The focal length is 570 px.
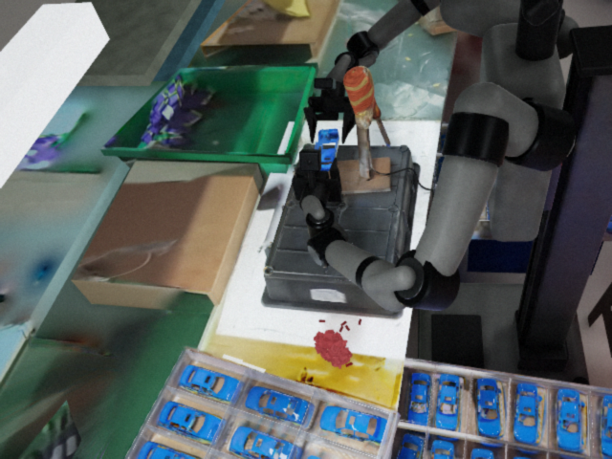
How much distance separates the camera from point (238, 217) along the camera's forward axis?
137.1 cm

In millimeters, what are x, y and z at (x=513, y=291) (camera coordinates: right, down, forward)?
(655, 195, 1805)

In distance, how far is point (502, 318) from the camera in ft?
5.751

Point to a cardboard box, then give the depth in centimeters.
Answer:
(201, 204), 141.9 centimeters

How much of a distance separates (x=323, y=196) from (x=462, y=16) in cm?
43.0

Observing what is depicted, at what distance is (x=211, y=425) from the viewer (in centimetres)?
109.3

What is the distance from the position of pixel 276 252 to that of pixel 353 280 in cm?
29.0

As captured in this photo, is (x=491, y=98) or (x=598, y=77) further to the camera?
(x=598, y=77)

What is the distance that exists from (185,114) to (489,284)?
1.106 metres

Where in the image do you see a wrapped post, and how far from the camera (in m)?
(350, 177), 1.325 m

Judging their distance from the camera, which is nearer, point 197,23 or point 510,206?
point 510,206

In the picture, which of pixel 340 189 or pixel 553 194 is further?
pixel 340 189

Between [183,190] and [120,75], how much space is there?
320 mm

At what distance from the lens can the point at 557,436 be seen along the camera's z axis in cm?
119.9

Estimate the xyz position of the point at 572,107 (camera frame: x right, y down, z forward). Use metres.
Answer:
(0.461, -0.211, 0.989)

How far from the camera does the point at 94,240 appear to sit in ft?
4.616

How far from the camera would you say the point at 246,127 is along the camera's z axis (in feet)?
5.483

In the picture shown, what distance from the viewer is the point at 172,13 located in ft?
4.662

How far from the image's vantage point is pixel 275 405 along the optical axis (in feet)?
3.543
